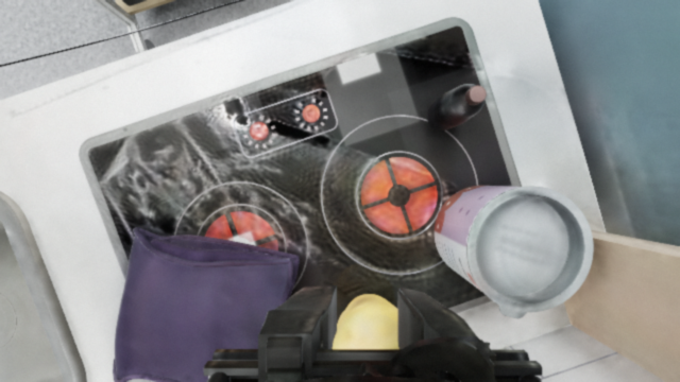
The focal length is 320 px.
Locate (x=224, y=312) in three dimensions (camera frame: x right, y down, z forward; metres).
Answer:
(-0.074, 0.078, 0.203)

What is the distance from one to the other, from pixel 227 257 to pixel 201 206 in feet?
0.129

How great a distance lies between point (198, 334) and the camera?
0.663ft

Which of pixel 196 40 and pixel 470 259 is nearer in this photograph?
pixel 470 259

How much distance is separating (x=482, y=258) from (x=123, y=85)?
24.9 cm

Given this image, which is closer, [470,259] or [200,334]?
[470,259]

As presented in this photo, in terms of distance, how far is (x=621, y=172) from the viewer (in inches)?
9.38

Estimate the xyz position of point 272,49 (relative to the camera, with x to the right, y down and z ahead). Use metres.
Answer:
(-0.045, -0.095, 0.212)

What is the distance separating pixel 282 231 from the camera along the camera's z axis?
212 mm

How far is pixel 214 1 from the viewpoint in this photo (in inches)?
32.38

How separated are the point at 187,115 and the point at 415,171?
0.156 meters

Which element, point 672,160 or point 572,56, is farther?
point 572,56

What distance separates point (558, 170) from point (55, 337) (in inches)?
14.11

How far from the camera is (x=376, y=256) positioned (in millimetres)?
214

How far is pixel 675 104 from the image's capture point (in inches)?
7.40

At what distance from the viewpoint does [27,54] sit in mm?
818

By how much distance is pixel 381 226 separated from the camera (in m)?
0.213
